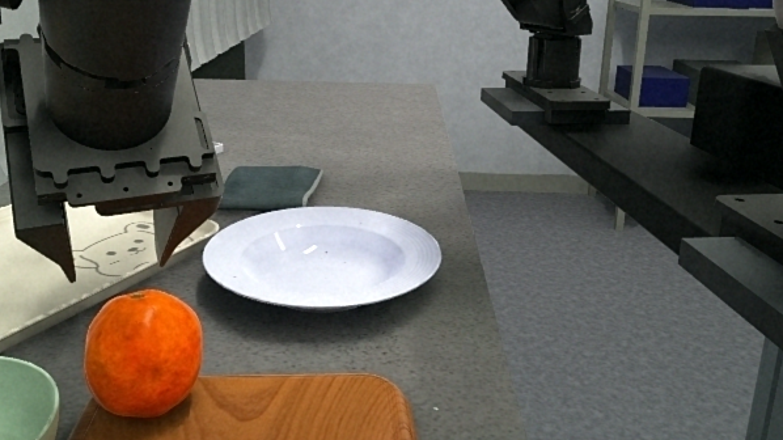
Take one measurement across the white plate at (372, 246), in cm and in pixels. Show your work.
True size ~ 21.9 cm
Edges: (202, 259), (440, 259)
Size in the image = 440 - 202 = 238 px
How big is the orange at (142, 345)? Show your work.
True size ~ 7.8 cm
Edges: (142, 291), (142, 417)
Size in the image = 417 - 291 = 126 px
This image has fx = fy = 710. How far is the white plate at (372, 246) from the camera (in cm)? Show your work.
Depth = focal length * true size / size in the image = 710 * 21.9 / 238 = 65.3 cm
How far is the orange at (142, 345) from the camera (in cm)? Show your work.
Depth = focal length * true size / size in the image = 710 * 7.8 / 126 = 44.0 cm
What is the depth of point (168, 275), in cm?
69.9
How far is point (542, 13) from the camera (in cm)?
80.7
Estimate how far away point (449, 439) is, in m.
0.470
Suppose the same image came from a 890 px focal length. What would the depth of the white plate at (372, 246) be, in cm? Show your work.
Depth = focal length * true size / size in the image = 890 * 21.9 / 238 = 81.9 cm
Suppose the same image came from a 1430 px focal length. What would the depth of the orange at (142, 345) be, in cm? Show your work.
Depth = focal length * true size / size in the image = 1430 * 7.8 / 126 = 88.5 cm
